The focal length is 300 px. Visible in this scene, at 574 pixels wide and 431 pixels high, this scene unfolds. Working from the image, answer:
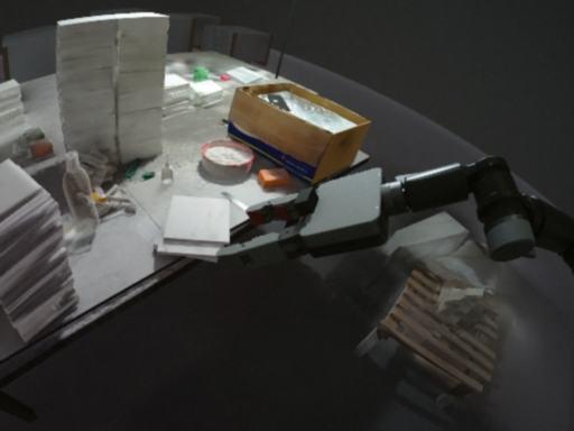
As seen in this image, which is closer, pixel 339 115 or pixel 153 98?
pixel 153 98

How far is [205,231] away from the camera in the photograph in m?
0.664

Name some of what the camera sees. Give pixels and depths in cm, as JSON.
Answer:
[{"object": "wooden pallet", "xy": [465, 385], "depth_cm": 106.1}, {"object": "open cardboard box", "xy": [283, 129], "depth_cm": 93.5}, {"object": "tile", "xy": [19, 256], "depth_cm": 31.5}]

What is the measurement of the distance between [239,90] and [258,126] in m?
0.155

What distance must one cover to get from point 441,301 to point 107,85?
5.322ft

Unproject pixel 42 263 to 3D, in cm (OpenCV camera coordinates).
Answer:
(-40.9, 8.0, 37.5)

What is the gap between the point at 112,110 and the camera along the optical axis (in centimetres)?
72.1

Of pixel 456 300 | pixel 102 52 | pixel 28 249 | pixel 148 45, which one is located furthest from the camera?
pixel 456 300

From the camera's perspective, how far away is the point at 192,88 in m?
1.313

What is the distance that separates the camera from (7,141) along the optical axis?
78.6 centimetres

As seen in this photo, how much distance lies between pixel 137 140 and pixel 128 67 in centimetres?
24.5

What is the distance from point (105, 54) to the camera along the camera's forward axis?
60.4cm

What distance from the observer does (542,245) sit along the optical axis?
0.310 m

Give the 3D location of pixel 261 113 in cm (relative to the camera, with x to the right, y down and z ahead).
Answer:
(-8.4, -33.7, 95.0)

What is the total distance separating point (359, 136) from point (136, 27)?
0.831 m

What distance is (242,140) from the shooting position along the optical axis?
1.072 m

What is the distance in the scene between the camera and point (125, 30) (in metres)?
0.597

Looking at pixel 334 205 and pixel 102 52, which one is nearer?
pixel 334 205
